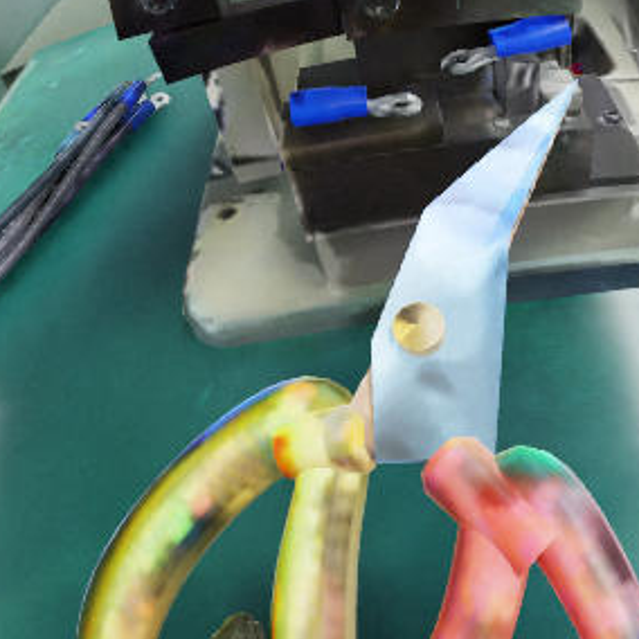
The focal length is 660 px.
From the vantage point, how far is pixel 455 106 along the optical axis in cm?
22.4

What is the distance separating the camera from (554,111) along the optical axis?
123 mm

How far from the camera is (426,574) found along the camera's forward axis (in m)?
0.192

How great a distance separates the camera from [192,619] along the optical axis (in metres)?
0.203

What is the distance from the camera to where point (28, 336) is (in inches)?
12.43

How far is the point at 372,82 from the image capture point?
0.741 feet

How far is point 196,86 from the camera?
1.428 feet

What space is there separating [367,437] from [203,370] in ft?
0.595

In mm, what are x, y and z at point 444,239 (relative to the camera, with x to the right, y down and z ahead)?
(20, -13, 107)

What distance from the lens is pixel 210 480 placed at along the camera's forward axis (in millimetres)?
107

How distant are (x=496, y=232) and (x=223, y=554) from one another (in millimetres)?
157

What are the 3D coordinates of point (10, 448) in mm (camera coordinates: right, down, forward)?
(-142, 53, 273)

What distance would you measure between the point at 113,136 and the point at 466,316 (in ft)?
1.168

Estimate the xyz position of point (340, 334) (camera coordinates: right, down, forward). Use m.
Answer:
(0.009, 0.006, 0.263)

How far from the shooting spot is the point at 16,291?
0.342m
